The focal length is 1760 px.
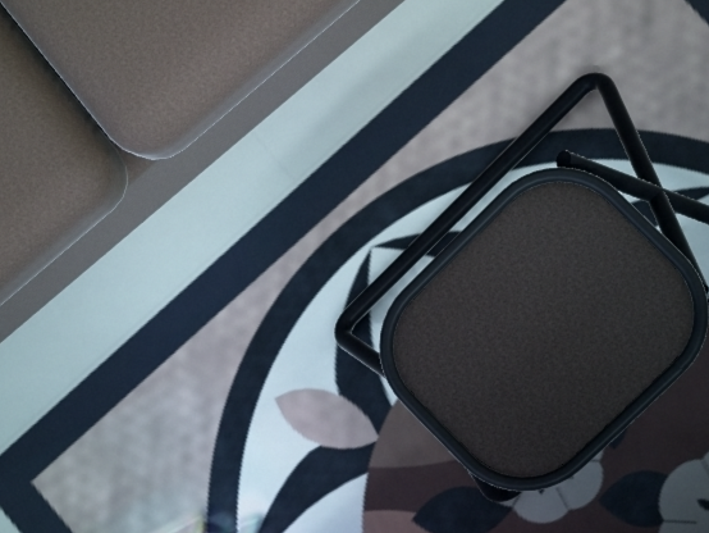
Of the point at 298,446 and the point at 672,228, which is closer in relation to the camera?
the point at 672,228

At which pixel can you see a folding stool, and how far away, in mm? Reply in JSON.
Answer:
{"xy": [549, 267], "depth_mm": 2013}

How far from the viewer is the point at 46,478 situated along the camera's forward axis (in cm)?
239.5

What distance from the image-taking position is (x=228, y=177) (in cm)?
238.1

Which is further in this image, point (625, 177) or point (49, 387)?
point (49, 387)

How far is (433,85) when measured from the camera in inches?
92.55

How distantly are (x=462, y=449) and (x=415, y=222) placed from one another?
0.426m

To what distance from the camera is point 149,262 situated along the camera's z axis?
239.0 cm

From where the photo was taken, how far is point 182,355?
237.8cm

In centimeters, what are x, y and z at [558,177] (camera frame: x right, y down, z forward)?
(23.3, -10.2, 201.5)

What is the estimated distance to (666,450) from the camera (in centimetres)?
229.0

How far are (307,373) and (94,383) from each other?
0.295m

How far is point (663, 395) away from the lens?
7.524 ft

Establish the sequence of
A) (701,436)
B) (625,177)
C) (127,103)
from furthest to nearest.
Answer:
(701,436) > (625,177) > (127,103)

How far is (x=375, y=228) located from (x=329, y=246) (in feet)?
0.218

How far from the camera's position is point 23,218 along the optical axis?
1.966 meters

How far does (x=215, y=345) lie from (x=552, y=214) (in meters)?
0.571

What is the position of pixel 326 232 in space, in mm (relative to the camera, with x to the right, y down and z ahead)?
(-37, -45, 2360)
